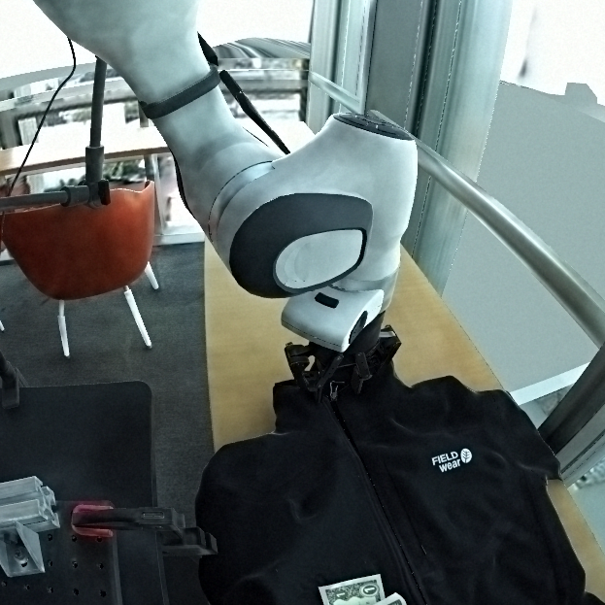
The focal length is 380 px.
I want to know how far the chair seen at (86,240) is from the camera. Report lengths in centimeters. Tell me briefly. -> 116.0 cm or so.
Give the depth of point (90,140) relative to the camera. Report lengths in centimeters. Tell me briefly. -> Depth: 41.2 cm.
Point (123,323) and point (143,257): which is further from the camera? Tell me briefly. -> Point (123,323) is farther.
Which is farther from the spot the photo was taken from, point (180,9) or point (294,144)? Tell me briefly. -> Point (294,144) is further.
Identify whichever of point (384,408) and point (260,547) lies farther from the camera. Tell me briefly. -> It would be point (384,408).
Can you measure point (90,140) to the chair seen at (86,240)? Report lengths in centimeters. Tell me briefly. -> It comes to 88.1 cm.
